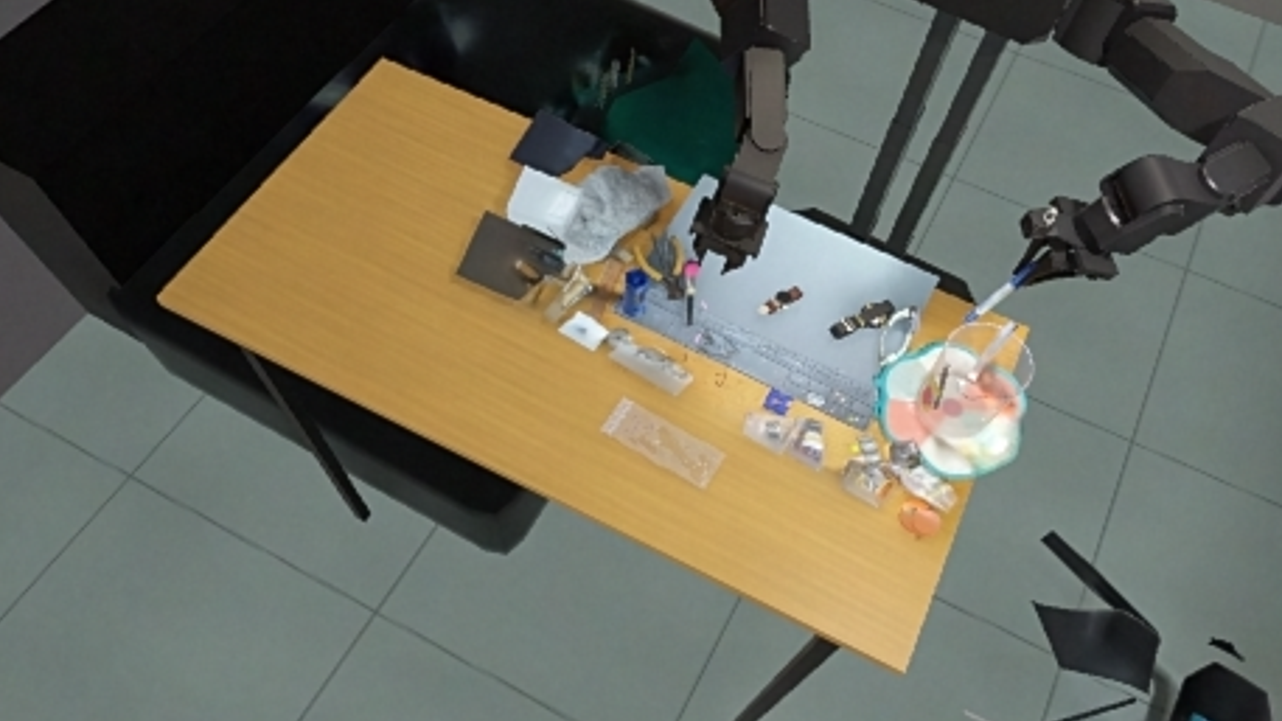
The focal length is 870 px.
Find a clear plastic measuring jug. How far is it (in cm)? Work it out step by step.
Position in the image: (980, 346)
Endpoints: (925, 421), (1015, 336)
Apparent span = √((1015 - 925)² + (421 - 336)²) = 124 px
Physical span ≈ 16.8 cm
Distance = focal length · physical span / apparent span = 870 · 16.8 / 124 = 117.9 cm
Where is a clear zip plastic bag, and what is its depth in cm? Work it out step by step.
Position in the image: (624, 419)
Endpoints: (611, 414), (715, 471)
Apparent span = √((715 - 611)² + (471 - 414)²) = 119 px
Physical span ≈ 17.4 cm
Distance = focal length · physical span / apparent span = 870 · 17.4 / 119 = 127.2 cm
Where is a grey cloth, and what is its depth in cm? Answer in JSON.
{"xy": [612, 211], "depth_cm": 145.6}
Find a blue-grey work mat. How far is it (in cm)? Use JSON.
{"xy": [817, 256], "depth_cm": 144.5}
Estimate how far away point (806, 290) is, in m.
1.413
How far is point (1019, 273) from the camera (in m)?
1.093
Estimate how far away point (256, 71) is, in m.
2.249
